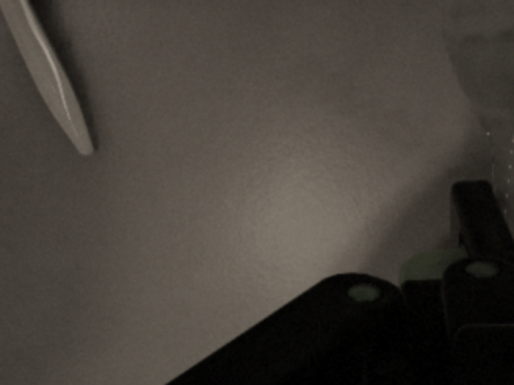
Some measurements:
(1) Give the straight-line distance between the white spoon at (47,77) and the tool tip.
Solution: 137 mm
